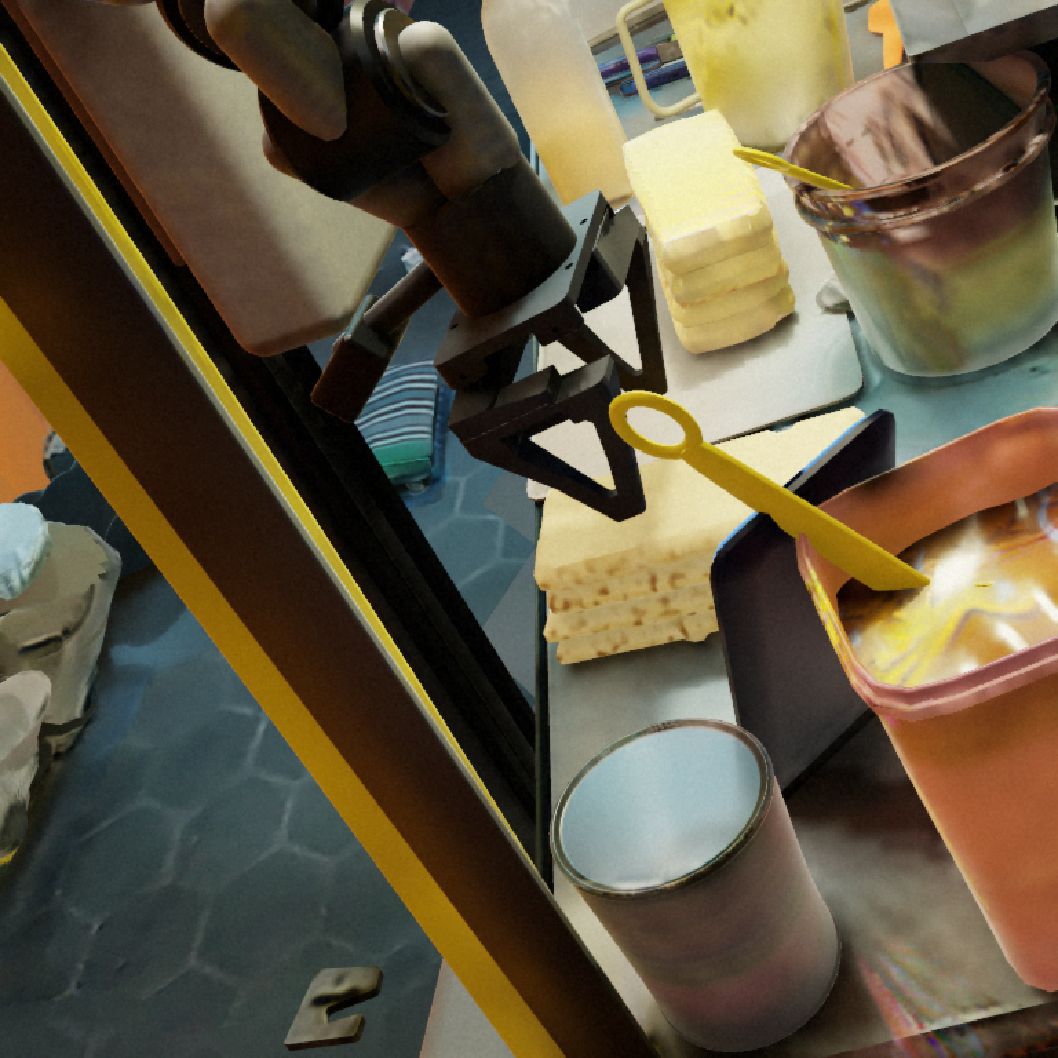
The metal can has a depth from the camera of 0.41 metres.
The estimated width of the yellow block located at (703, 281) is 0.07 metres.
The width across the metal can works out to 0.07 metres.
